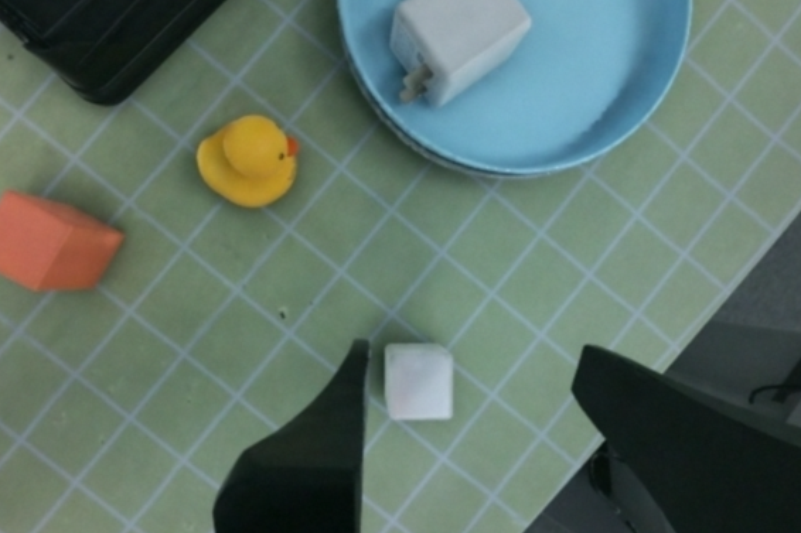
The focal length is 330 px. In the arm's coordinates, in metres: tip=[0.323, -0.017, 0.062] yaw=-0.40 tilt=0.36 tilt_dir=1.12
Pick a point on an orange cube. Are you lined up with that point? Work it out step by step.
Orange cube: at (41, 233)
Where the gripper would land: (427, 330)
Error right in the picture ≈ -0.190 m
Error up in the picture ≈ 0.044 m
Picture right, in the arm's axes = (cos(yaw), sin(yaw)) = (cos(-0.40), sin(-0.40)) = (0.921, -0.389)
Picture up, in the arm's axes = (-sin(yaw), cos(yaw)) = (0.389, 0.921)
Move = error right * picture right + error up * picture up = -0.190 * (0.921, -0.389) + 0.044 * (0.389, 0.921) = (-0.158, 0.114) m
New position = tip + move = (0.323, -0.017) + (-0.158, 0.114) = (0.165, 0.097) m
Distance to move = sqrt((-0.158)^2 + 0.114^2) = 0.195 m
Lined up (within 0.02 m)? 0.195 >= 0.02, so no
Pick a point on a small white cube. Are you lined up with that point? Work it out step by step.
Small white cube: at (423, 372)
Where the gripper would land: (427, 330)
Error right in the picture ≈ -0.008 m
Error up in the picture ≈ -0.017 m
Picture right, in the arm's axes = (cos(yaw), sin(yaw)) = (cos(-0.40), sin(-0.40)) = (0.921, -0.389)
Picture up, in the arm's axes = (-sin(yaw), cos(yaw)) = (0.389, 0.921)
Move = error right * picture right + error up * picture up = -0.008 * (0.921, -0.389) + (-0.017) * (0.389, 0.921) = (-0.014, -0.013) m
New position = tip + move = (0.323, -0.017) + (-0.014, -0.013) = (0.309, -0.030) m
Distance to move = sqrt((-0.014)^2 + (-0.013)^2) = 0.019 m
Lined up (within 0.02 m)? 0.019 < 0.02, so yes
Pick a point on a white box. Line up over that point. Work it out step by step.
White box: at (463, 44)
Where the gripper would land: (427, 330)
Error right in the picture ≈ 0.001 m
Error up in the picture ≈ 0.141 m
Picture right, in the arm's axes = (cos(yaw), sin(yaw)) = (cos(-0.40), sin(-0.40)) = (0.921, -0.389)
Picture up, in the arm's axes = (-sin(yaw), cos(yaw)) = (0.389, 0.921)
Move = error right * picture right + error up * picture up = 0.001 * (0.921, -0.389) + 0.141 * (0.389, 0.921) = (0.056, 0.129) m
New position = tip + move = (0.323, -0.017) + (0.056, 0.129) = (0.379, 0.112) m
Distance to move = sqrt(0.056^2 + 0.129^2) = 0.141 m
Lined up already (within 0.02 m)? 0.141 >= 0.02, so no
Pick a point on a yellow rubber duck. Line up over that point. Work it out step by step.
Yellow rubber duck: at (248, 144)
Where the gripper would land: (427, 330)
Error right in the picture ≈ -0.095 m
Error up in the picture ≈ 0.088 m
Picture right, in the arm's axes = (cos(yaw), sin(yaw)) = (cos(-0.40), sin(-0.40)) = (0.921, -0.389)
Picture up, in the arm's axes = (-sin(yaw), cos(yaw)) = (0.389, 0.921)
Move = error right * picture right + error up * picture up = -0.095 * (0.921, -0.389) + 0.088 * (0.389, 0.921) = (-0.053, 0.118) m
New position = tip + move = (0.323, -0.017) + (-0.053, 0.118) = (0.270, 0.101) m
Distance to move = sqrt((-0.053)^2 + 0.118^2) = 0.129 m
Lined up already (within 0.02 m)? 0.129 >= 0.02, so no
